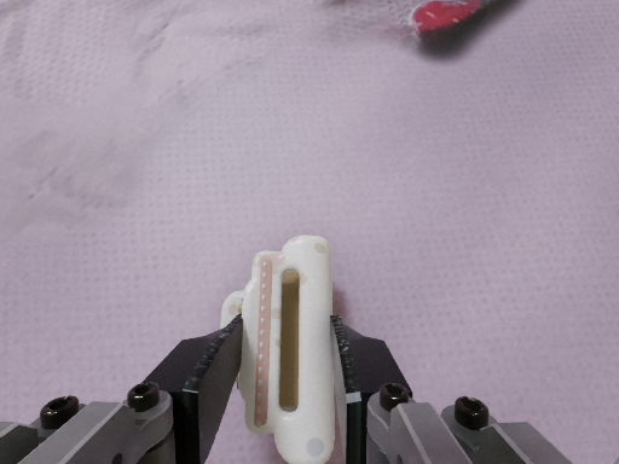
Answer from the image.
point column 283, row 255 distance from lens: 5 inches
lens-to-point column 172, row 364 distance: 3 inches
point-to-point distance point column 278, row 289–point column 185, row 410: 2 inches
